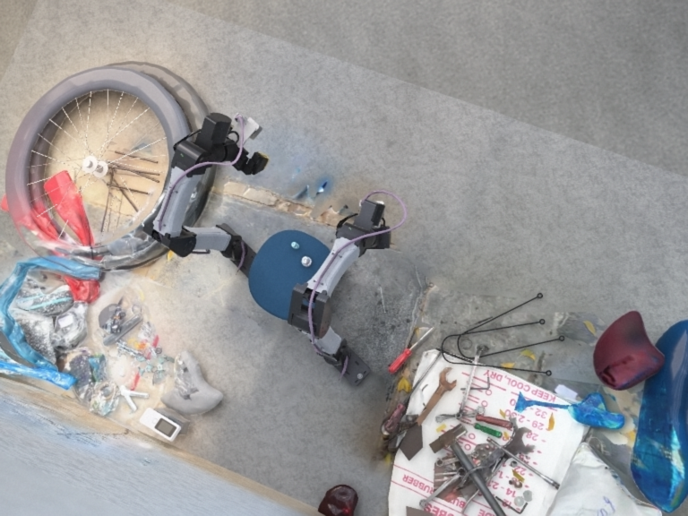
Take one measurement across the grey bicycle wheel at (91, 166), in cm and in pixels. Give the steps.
True size ~ 66.7 cm
Edges: (60, 264), (123, 67)
Size in the image = sqrt((123 - 60)**2 + (264 - 67)**2) = 207 px
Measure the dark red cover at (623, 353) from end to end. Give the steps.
True size ~ 16.2 cm
Edges: (608, 326), (640, 383)
Size in the image = sqrt((640 - 608)**2 + (383 - 326)**2) = 65 px
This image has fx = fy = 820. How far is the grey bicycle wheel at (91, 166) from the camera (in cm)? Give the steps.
Distance = focal length * true size / size in the image = 820 * 66.7 / 207 = 264.2 cm
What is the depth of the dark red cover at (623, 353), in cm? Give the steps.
Distance = focal length * true size / size in the image = 820 * 16.2 / 65 = 204.4 cm
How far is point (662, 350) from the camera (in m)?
2.08
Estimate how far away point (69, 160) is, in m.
2.65
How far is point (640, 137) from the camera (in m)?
2.26
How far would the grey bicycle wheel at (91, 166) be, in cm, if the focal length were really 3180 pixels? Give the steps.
Distance = focal length * true size / size in the image = 3180 * 66.7 / 207 = 1024.7 cm
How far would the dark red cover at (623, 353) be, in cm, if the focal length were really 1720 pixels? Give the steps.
Distance = focal length * true size / size in the image = 1720 * 16.2 / 65 = 428.7 cm
